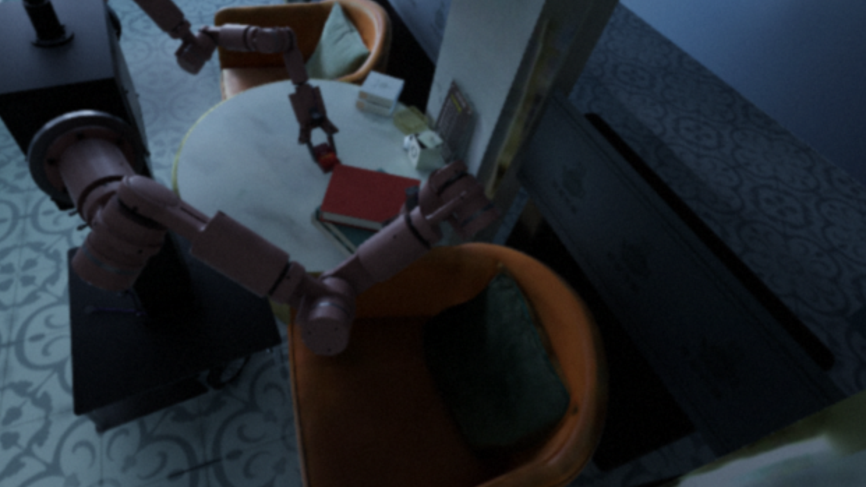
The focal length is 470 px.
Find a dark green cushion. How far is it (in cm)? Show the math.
Position in the image: (495, 394)
Edges: (460, 302), (532, 446)
Size in pixels = sqrt((532 - 460)**2 + (446 - 302)**2) = 161 px
Actual size ~ 38.6 cm
Depth = focal length * actual size / size in pixels = 470 * 38.6 / 161 = 112.7 cm
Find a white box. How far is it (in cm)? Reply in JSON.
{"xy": [386, 96], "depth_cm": 152.2}
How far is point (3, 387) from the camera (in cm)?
158.1
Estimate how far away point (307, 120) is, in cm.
129.3
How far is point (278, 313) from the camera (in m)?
1.83
